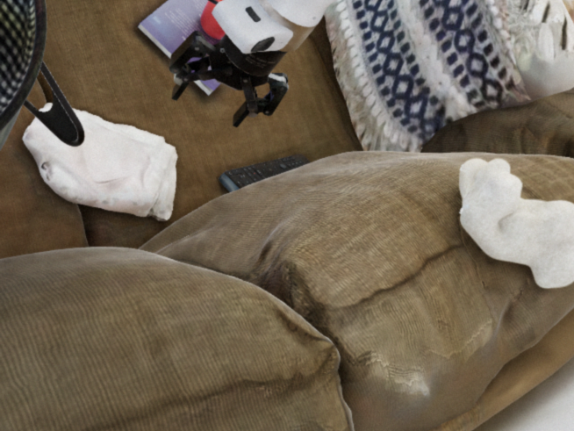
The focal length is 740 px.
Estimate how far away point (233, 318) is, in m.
0.614
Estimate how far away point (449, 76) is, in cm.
120.3
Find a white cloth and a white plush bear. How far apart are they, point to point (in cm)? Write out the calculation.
White cloth: at (110, 151), depth ≈ 103.6 cm
White plush bear: at (498, 208), depth ≈ 77.9 cm
Offset across the image ≈ 49.1 cm
Depth offset = 103.6 − 77.9 = 25.7 cm
Straight-line distance = √(offset across the image² + depth offset²) = √(49.1² + 25.7²) = 55.4 cm
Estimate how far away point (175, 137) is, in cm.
112.7
